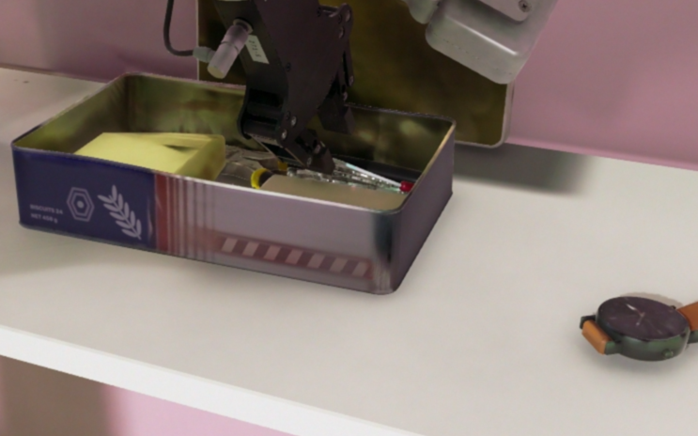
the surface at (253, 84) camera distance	527mm
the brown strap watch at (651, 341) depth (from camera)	472mm
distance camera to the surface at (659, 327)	482mm
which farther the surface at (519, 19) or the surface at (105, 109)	the surface at (105, 109)
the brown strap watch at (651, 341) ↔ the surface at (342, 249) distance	156mm
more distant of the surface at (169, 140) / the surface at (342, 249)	the surface at (169, 140)
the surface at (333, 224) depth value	526mm
